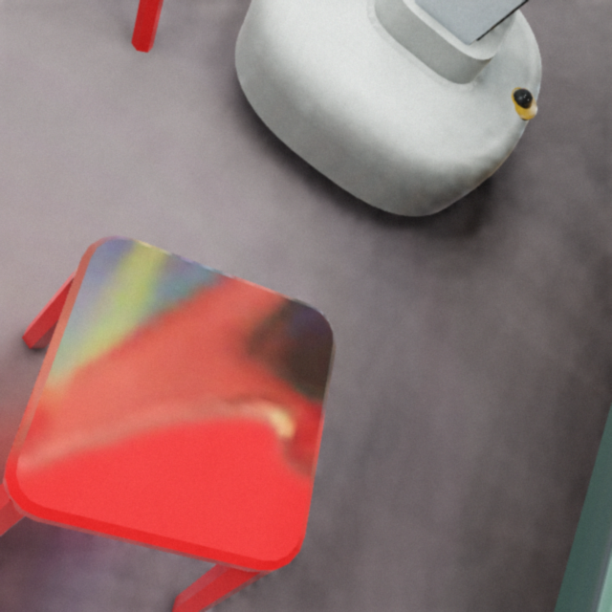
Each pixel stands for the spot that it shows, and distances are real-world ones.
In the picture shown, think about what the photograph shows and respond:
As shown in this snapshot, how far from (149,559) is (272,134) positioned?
0.811 meters

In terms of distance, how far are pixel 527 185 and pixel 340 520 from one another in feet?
3.033

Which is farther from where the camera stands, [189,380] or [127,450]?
[189,380]

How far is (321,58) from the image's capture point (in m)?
1.183

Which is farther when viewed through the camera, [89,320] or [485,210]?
[485,210]

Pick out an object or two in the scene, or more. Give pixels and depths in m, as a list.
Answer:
- red stool (117, 427): 0.645 m

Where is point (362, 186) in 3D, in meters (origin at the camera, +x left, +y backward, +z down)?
(-0.104, -1.318, -0.218)

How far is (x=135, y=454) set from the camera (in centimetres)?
64.3

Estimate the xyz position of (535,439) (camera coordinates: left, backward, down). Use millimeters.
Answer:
(-453, -1415, 263)

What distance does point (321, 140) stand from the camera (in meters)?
1.265

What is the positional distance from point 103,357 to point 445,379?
2.783 feet

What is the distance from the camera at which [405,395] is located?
132.3cm

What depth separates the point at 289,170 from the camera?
54.93 inches

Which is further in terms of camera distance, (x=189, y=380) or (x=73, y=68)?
(x=73, y=68)

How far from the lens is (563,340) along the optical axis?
1.544 meters

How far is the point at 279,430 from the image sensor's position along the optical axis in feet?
2.330

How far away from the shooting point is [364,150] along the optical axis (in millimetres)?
1238

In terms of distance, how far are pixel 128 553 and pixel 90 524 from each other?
45.3 cm
